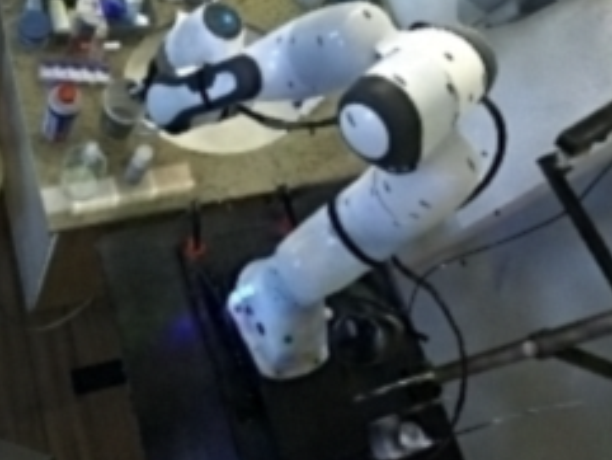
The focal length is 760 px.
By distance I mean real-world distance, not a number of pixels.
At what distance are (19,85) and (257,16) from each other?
58.8cm

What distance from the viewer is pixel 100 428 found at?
6.956ft

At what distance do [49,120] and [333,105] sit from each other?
2.166 ft

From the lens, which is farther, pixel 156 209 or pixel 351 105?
pixel 156 209

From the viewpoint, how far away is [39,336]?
6.982ft

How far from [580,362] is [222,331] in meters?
0.59

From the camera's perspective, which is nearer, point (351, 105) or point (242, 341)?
point (351, 105)

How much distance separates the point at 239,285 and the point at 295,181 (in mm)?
312

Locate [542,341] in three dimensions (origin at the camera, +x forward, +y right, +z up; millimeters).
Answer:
(1251, 352, -164)

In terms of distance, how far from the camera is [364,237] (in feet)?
3.43

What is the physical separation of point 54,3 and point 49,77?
17.1cm

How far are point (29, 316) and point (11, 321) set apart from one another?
5.2 centimetres

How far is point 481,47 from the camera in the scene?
0.90 meters

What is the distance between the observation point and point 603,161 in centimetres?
151.2

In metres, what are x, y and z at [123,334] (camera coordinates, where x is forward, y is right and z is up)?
(1.380, -0.337, -0.188)

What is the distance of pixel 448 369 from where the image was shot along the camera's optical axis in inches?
57.64

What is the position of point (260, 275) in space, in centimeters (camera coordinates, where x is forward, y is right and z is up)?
(136.0, -8.6, -7.8)

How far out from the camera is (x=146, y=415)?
4.434ft

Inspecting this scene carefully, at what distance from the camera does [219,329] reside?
1420mm

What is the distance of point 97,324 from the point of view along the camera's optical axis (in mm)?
2207

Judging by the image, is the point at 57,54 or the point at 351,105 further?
the point at 57,54
